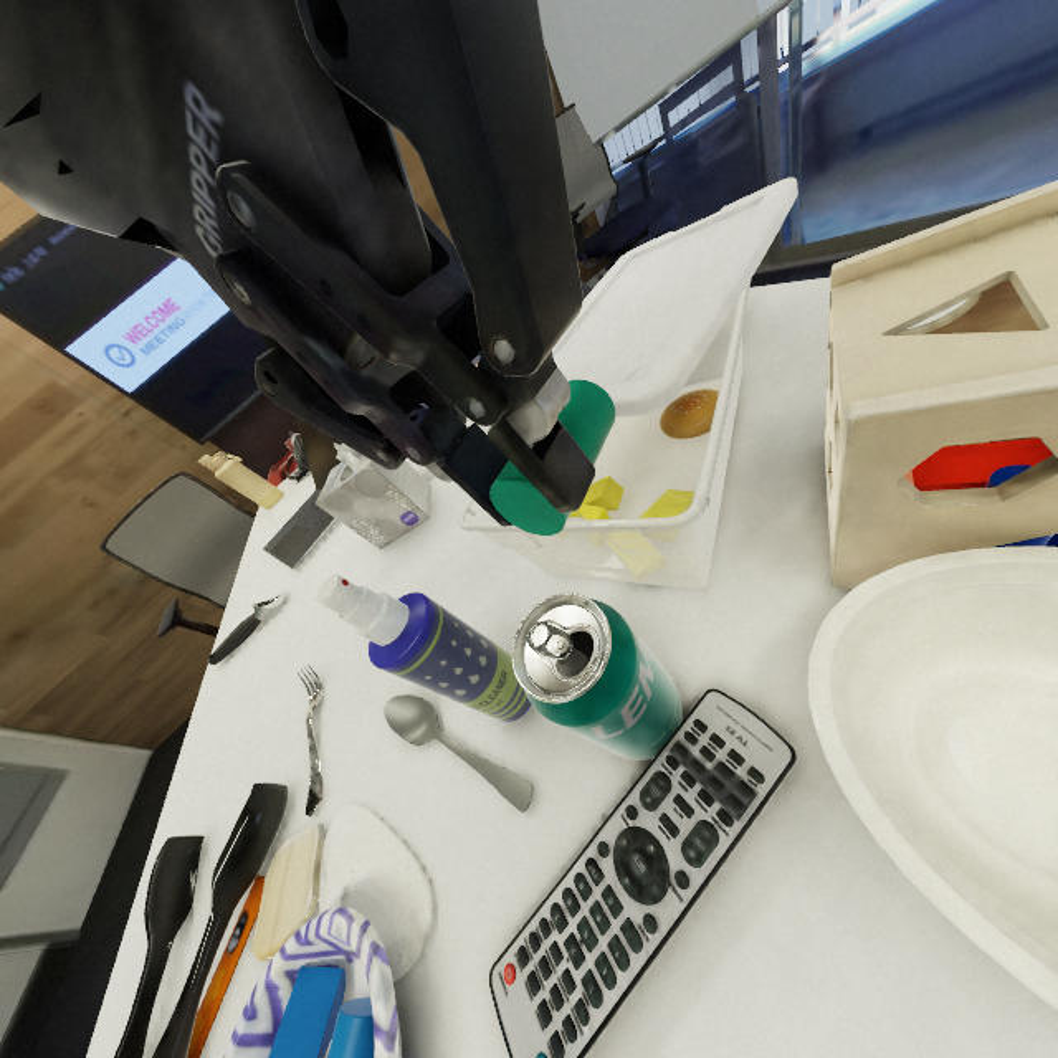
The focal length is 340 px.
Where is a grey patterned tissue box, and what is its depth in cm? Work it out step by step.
Location: (351, 483)
Opposite edges: (325, 484), (429, 517)
Span in the image = √((429 − 325)² + (517 − 484)²) = 109 px
Actual span ≈ 17.3 cm
Distance = focal length × actual span ÷ span in the image = 340 × 17.3 ÷ 109 = 54.0 cm
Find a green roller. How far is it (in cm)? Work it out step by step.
Location: (539, 516)
Opposite edges: (496, 480), (558, 533)
Span in the image = √((558 − 496)² + (533 − 480)²) = 82 px
Actual span ≈ 3.0 cm
Distance = focal length × actual span ÷ span in the image = 340 × 3.0 ÷ 82 = 12.4 cm
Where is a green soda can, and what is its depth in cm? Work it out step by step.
Location: (617, 680)
Opposite edges: (553, 722), (639, 636)
Span in the image = √((639 − 553)² + (722 − 636)²) = 122 px
Actual span ≈ 5.9 cm
Distance = focal length × actual span ÷ span in the image = 340 × 5.9 ÷ 122 = 16.4 cm
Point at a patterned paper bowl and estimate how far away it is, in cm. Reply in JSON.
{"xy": [343, 949], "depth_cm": 23.1}
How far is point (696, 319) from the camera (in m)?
0.263
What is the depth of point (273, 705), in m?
0.488
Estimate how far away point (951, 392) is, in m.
0.121
